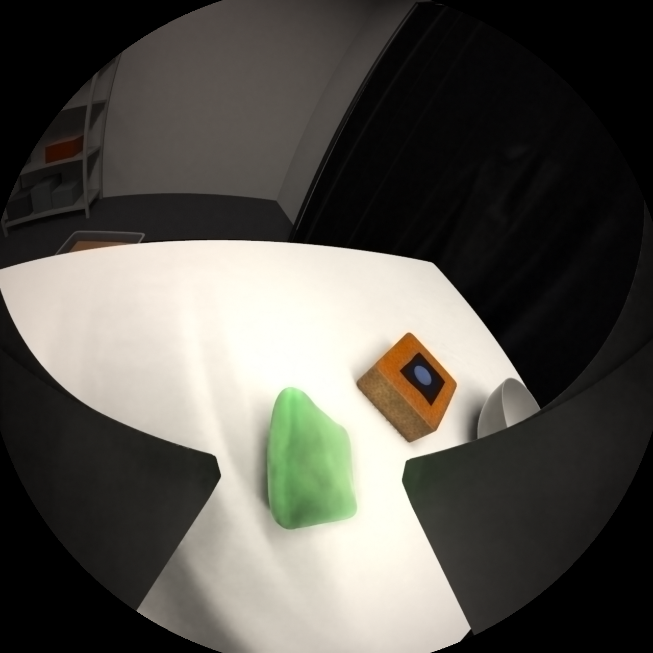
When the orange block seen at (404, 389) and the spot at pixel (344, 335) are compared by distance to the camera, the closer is the orange block seen at (404, 389).
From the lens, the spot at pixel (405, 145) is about 81 cm away.
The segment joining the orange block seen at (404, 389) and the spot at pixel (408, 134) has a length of 116 cm.
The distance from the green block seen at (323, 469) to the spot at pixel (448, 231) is 92 cm.
